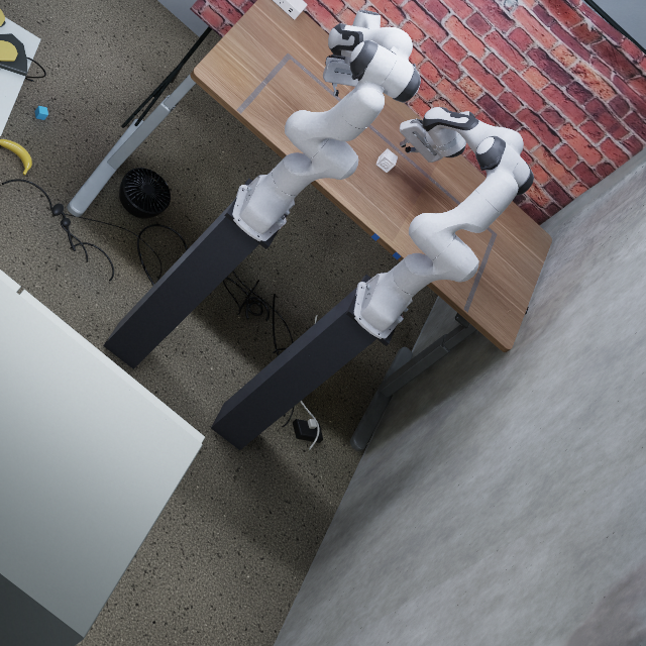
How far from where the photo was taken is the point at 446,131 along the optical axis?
4.313 meters

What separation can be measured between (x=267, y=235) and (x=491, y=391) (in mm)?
979

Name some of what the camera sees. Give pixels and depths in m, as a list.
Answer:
- floor fan (142, 195): 5.085 m

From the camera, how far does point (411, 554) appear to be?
395.1 cm

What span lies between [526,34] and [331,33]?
3.058 ft

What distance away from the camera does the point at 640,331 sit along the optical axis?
145.34 inches

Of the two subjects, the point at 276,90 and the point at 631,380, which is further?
the point at 276,90

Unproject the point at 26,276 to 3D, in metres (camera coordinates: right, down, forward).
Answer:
(-1.067, -0.169, 4.615)

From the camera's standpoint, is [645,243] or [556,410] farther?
[645,243]

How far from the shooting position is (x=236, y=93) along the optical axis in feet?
14.265

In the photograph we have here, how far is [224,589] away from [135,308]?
103.8 centimetres

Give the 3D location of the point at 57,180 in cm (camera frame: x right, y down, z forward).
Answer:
(-102.6, -55.1, 494.1)

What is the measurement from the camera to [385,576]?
157.60 inches

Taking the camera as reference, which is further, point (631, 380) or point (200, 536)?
point (200, 536)

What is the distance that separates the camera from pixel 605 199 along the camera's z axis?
4874 millimetres

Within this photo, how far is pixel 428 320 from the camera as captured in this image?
5806 millimetres

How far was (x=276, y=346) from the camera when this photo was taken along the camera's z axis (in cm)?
515.7

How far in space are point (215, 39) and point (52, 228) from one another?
161.0 cm
